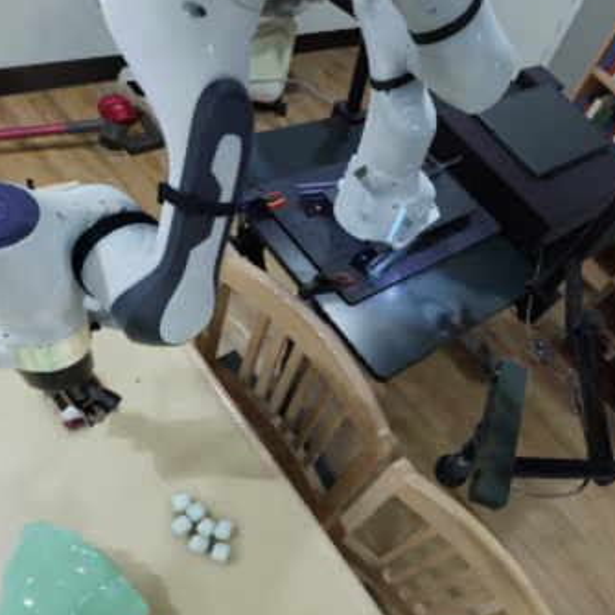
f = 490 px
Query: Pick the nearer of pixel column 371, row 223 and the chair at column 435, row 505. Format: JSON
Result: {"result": "chair at column 435, row 505"}
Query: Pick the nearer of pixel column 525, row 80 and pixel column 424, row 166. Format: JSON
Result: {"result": "pixel column 424, row 166"}
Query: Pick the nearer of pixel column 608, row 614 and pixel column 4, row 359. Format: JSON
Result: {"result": "pixel column 4, row 359"}
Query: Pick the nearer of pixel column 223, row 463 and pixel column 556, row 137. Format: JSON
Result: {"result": "pixel column 223, row 463"}
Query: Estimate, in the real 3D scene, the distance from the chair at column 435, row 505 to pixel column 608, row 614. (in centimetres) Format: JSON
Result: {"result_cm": 131.4}
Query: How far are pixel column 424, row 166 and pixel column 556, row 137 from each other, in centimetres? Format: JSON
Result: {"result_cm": 37.4}
